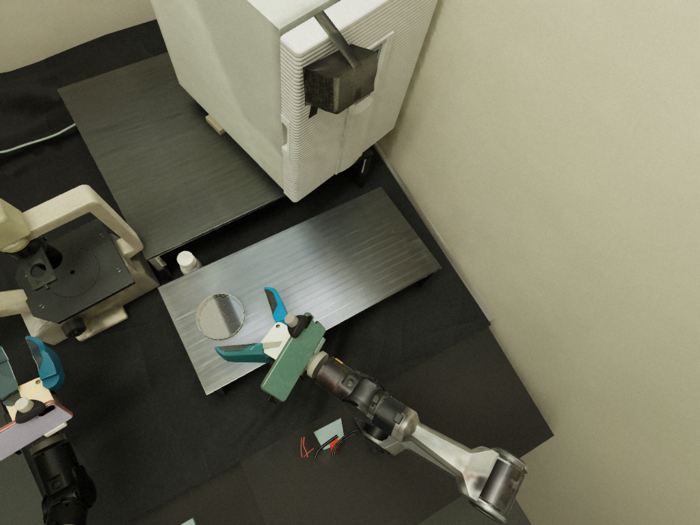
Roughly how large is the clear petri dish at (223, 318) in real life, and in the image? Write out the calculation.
Real span ~ 10.2 cm
Opposite edges: (196, 316), (245, 316)
Span in pixels = 245 - 196 = 49 px
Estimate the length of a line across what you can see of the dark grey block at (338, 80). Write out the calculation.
Real span ~ 12.3 cm
Opposite edges: (304, 98), (377, 62)
Span in pixels = sqrt((377 - 304)**2 + (98 - 62)**2) = 81 px
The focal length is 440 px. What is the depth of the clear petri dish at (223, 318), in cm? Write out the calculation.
Depth = focal length * real span / span in pixels = 440 * 10.2 / 49 = 91.6 cm
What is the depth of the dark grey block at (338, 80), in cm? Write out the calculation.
Depth = focal length * real span / span in pixels = 440 * 12.3 / 81 = 66.8 cm
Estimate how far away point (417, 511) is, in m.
1.01
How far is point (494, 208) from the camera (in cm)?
97.9
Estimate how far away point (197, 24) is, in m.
0.78
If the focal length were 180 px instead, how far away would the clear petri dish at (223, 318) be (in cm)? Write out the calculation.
Depth = focal length * real span / span in pixels = 180 * 10.2 / 49 = 37.5 cm
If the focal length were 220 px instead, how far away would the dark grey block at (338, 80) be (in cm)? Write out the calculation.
Depth = focal length * real span / span in pixels = 220 * 12.3 / 81 = 33.4 cm
